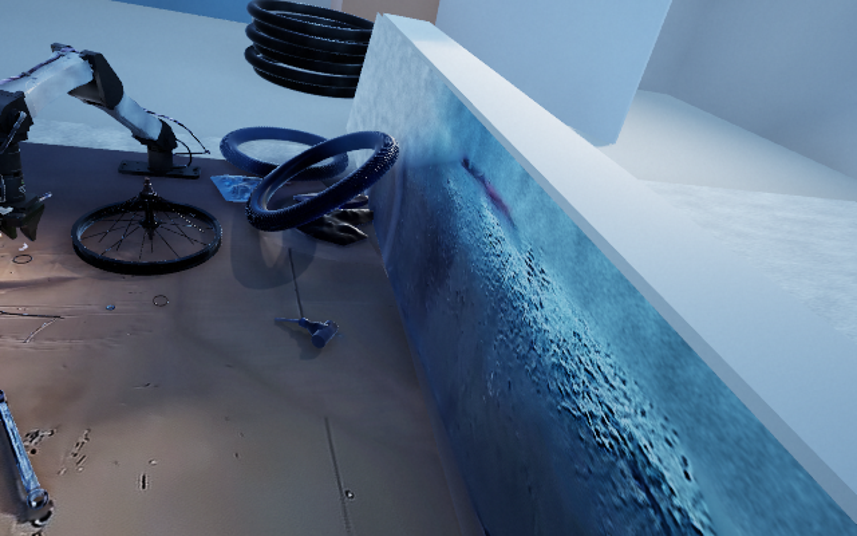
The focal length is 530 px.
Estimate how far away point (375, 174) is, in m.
1.239
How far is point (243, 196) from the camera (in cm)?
142.9
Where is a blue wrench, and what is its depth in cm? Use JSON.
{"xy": [28, 475], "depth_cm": 67.5}
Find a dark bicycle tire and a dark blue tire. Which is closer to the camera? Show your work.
Dark bicycle tire: at (267, 223), depth ≈ 123.6 cm
Dark blue tire: at (263, 168), depth ≈ 156.3 cm
Comparison: 123.6 < 156.3
Closer to the camera: dark bicycle tire
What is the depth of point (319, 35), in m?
2.325
